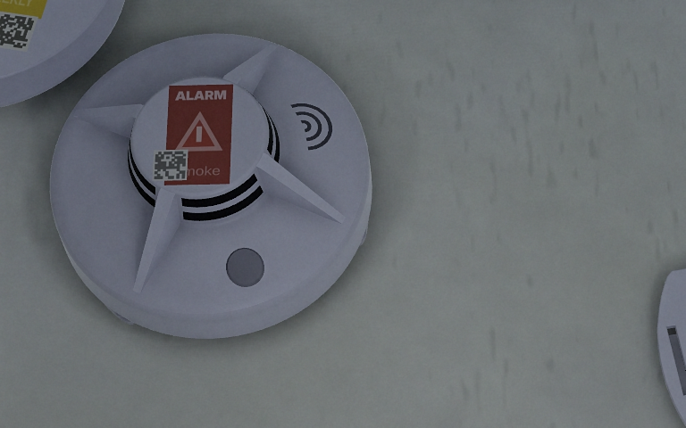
(1) I want to know how far the point at 348,370 is from the camera.
Solution: around 682 mm
(2) I want to know how far the point at 397,379 is from the camera.
Solution: around 680 mm
(3) I want to know how far the point at 648,204 is from the camera.
Solution: around 700 mm
(4) I want to know how far the point at 482,273 is from the camera.
Solution: around 693 mm
(5) I want to know how far the point at 436,9 is from the camera.
Solution: around 735 mm
(6) I want to know how far the point at 481,53 is from the camera.
Solution: around 727 mm
(7) depth from camera for the point at 86,144
Solution: around 691 mm
